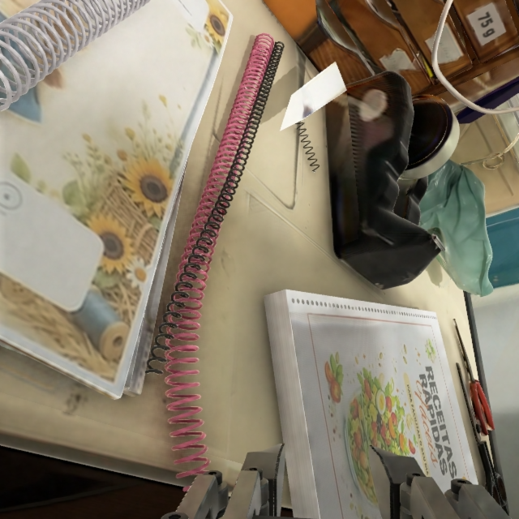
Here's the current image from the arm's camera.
[INFO] which closer to hand, the black tape dispenser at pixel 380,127 or the white strip: the white strip
[INFO] sideways and up-down TCP shift to pixel 267,80: left 0.039 m, then up 0.232 m
[INFO] remaining end effector advance to the long pink coil at pixel 194,228: 0.045 m
[INFO] the long pink coil at pixel 194,228 left or right of hand: left
[INFO] pixel 35,510 left-right relation to gripper: left
[INFO] approach-axis distance from fingertips to pixel 35,510: 0.057 m
[INFO] tip-to-pixel 396,308 offset: right 0.072 m, then up 0.051 m, then forward 0.243 m
